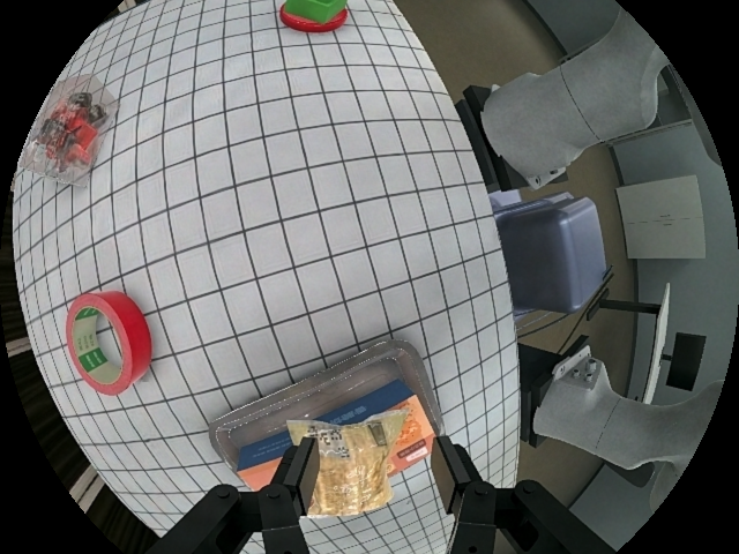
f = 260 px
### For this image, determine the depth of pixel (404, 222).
approx. 10.7 in

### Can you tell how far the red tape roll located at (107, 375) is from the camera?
approx. 5.9 in

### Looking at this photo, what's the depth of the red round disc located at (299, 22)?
approx. 8.1 in

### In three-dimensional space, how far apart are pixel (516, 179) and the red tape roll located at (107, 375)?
approx. 22.2 in

